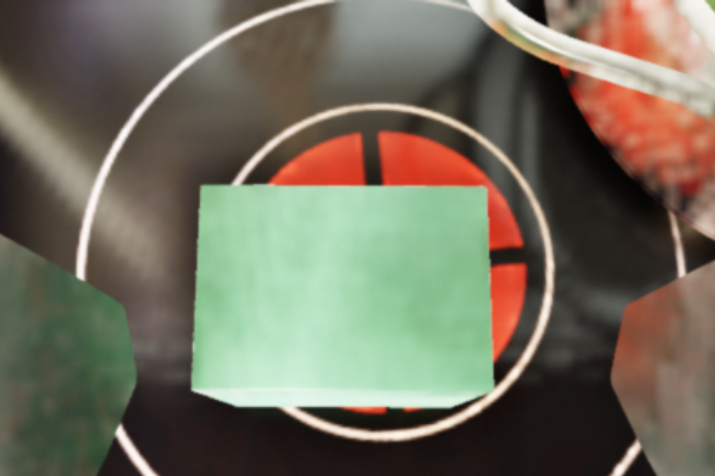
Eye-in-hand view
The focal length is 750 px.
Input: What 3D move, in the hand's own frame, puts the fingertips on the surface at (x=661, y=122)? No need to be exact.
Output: In the tool frame, the surface at (x=661, y=122) is offset from the fingertips by 4 cm to the right, 2 cm up and 3 cm forward.
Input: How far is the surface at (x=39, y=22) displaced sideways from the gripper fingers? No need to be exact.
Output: The left/right gap between the gripper fingers and the surface at (x=39, y=22) measures 6 cm to the left.
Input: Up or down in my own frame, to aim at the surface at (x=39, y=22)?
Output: Aiming the end effector at the surface at (x=39, y=22) requires, in the camera image, a move up.
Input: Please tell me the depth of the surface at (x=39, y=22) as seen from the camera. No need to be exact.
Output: The distance between the lens and the surface at (x=39, y=22) is 14 cm.
